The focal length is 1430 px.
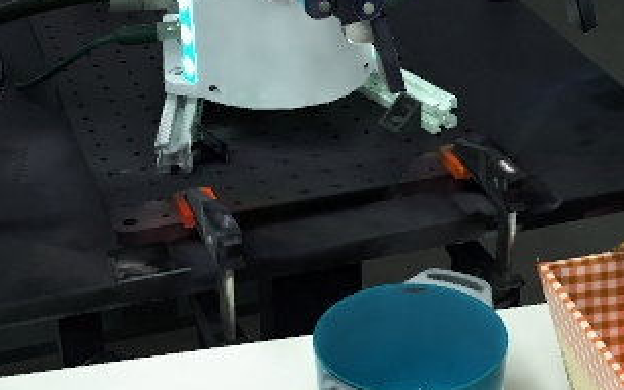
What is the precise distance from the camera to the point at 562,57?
50.51 inches

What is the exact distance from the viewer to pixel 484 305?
2.813 ft

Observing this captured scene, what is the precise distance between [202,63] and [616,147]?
0.334 metres

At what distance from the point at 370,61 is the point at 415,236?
0.603ft

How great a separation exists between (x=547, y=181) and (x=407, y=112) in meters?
0.128

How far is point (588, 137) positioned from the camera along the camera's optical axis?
3.750ft

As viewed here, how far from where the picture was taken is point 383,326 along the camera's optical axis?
89.1cm

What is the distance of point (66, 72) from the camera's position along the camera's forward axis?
49.05 inches

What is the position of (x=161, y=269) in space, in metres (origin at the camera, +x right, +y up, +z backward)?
(-0.102, -0.050, -0.983)

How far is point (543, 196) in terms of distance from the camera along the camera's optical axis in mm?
1060

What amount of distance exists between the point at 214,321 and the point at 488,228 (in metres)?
0.210

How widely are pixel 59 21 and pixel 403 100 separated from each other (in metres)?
0.382

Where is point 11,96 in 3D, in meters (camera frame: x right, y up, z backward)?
(-0.255, 0.084, -1.235)

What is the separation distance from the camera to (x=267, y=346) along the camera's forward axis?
3.177 feet

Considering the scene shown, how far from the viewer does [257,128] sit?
1.141 meters

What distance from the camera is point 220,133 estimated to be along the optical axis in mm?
1136

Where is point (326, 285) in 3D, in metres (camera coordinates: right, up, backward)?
(0.012, -0.072, -1.150)

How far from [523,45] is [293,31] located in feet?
1.027
